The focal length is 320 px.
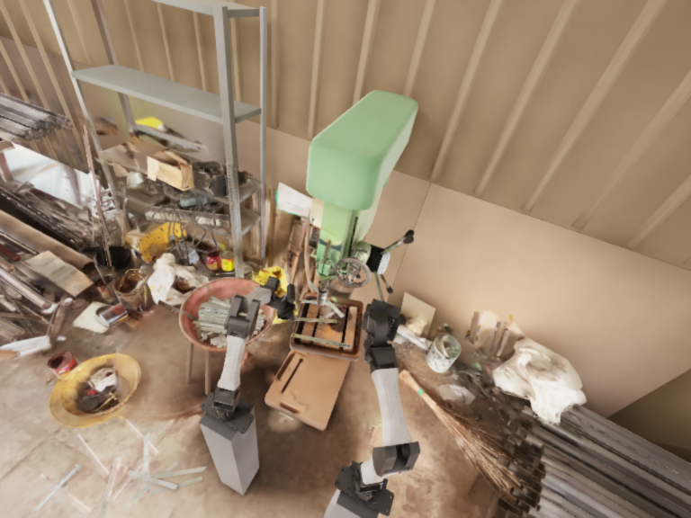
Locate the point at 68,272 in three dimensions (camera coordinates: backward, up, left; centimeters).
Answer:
(-229.8, -9.9, 196.6)

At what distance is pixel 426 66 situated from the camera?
1475 mm

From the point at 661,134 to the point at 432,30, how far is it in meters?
1.017

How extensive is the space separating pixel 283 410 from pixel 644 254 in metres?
2.111

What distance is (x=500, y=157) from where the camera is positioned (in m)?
1.566

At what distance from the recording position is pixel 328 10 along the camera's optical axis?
150.4 centimetres

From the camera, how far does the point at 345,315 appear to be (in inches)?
65.83

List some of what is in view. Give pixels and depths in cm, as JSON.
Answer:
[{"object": "yellow basin", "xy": [76, 390], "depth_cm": 185.6}, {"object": "drill press work tray", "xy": [345, 334], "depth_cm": 156.1}, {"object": "grey slotted rack", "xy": [125, 86], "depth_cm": 175.0}, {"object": "straw broom", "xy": [422, 394], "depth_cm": 219.1}, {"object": "green drill press", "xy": [338, 184], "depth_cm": 101.6}]

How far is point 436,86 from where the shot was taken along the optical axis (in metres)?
1.507

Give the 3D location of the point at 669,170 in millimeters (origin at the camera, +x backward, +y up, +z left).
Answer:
(-1343, 368, -1346)

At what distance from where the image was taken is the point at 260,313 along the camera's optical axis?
1.690m

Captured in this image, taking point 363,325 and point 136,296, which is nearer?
point 363,325

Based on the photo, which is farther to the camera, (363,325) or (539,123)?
(539,123)

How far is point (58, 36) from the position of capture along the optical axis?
1690 mm

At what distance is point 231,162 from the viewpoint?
5.799ft

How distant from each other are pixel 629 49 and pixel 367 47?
1016mm

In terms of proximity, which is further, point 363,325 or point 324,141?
point 363,325

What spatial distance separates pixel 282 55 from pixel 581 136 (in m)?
1.488
